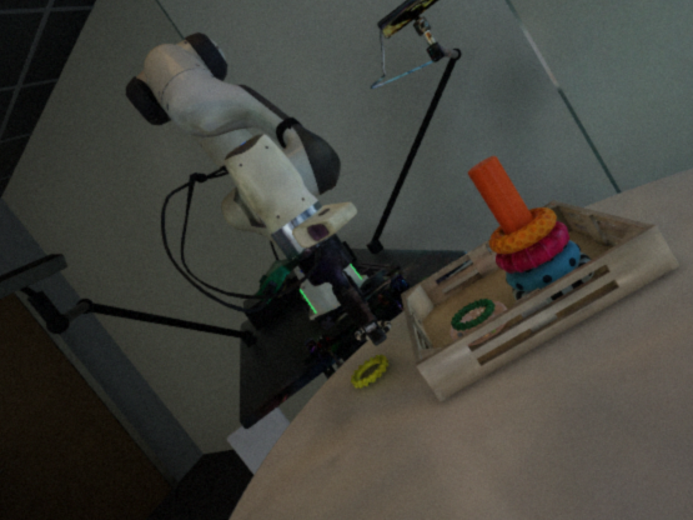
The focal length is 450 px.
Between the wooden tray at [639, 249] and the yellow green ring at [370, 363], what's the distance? 416 mm
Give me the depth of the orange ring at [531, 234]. 544 mm
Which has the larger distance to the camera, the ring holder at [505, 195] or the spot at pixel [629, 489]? the ring holder at [505, 195]
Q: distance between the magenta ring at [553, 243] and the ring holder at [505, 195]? 81 mm
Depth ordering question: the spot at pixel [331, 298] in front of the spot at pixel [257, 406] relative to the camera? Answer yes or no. no
